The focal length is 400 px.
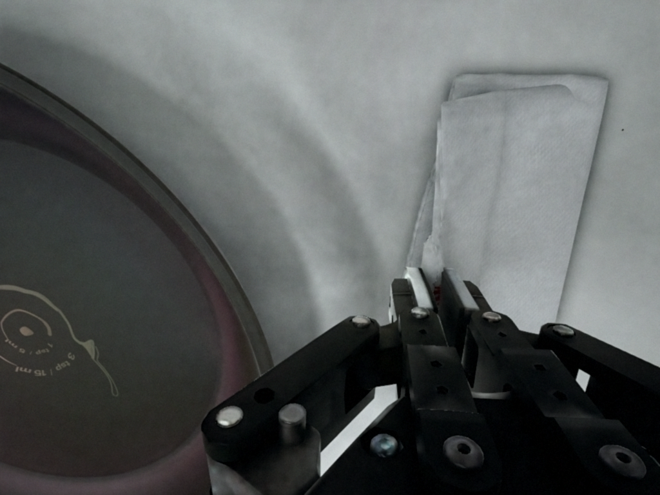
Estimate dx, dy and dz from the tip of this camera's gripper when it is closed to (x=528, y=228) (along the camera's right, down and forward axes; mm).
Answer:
(50, -26, 15)

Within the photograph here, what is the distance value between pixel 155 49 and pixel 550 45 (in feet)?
0.546

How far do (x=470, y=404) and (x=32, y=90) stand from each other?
0.153 m

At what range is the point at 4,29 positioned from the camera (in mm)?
174

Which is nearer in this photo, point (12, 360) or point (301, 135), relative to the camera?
point (301, 135)

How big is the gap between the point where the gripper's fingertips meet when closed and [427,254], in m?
0.018

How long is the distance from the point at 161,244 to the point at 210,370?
79mm

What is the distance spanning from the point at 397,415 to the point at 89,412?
0.237 meters

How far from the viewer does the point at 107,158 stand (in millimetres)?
178

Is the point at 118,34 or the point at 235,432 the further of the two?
the point at 118,34

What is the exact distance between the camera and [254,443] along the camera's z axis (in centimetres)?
8.2

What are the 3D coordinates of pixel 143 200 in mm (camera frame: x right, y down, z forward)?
(-90, -22, 192)

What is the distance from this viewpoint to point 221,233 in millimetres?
202

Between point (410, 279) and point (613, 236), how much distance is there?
114 mm

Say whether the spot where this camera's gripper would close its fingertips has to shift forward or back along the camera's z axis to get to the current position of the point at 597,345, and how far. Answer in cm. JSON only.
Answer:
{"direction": "back", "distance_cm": 5.9}

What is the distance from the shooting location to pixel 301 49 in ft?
0.557

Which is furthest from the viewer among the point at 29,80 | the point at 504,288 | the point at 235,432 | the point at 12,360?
the point at 12,360

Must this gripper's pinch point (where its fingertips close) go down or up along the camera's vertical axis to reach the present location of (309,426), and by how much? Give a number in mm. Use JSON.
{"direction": "down", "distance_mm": 23}

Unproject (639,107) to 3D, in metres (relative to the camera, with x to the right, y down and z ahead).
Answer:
(0.132, -0.060, 0.170)

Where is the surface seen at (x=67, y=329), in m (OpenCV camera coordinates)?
(-0.148, 0.046, 0.225)

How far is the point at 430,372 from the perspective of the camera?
90 millimetres

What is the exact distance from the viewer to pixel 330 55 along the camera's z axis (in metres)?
0.170

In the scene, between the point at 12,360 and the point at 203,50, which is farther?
the point at 12,360

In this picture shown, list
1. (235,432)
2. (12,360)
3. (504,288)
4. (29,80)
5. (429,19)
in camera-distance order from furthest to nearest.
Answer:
(12,360) > (504,288) > (429,19) > (29,80) > (235,432)

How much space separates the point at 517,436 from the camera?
0.082m

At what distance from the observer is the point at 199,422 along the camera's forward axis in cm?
24.4

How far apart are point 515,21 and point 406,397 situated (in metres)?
0.155
